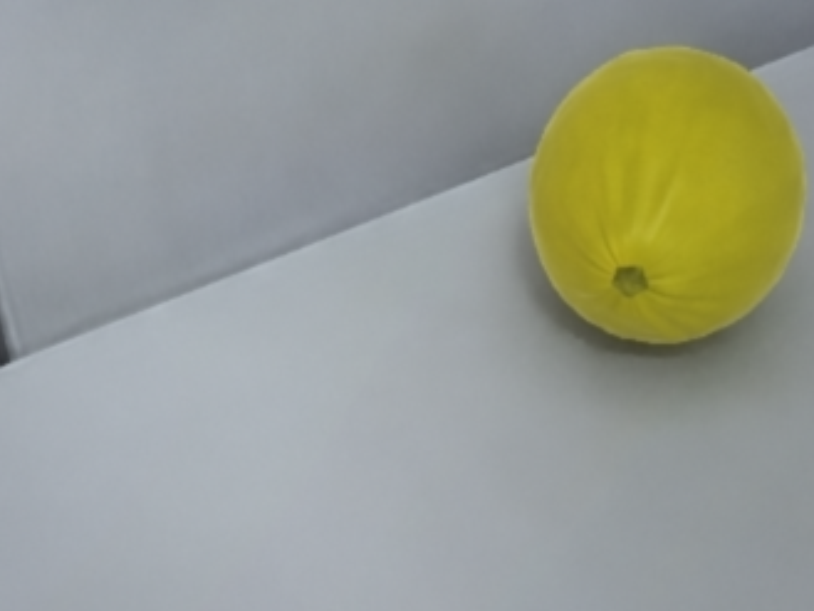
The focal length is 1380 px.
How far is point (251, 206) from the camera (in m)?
0.38
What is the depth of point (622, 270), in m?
0.29
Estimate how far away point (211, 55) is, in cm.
35.5
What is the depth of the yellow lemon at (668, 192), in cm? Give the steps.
Real span ≈ 6.8 cm
Endpoints: (668, 47), (668, 343)
Apparent span = 343 − 47 = 296 px
Distance from the camera = focal length × real span / apparent span = 1380 × 6.8 / 296 = 31.7 cm
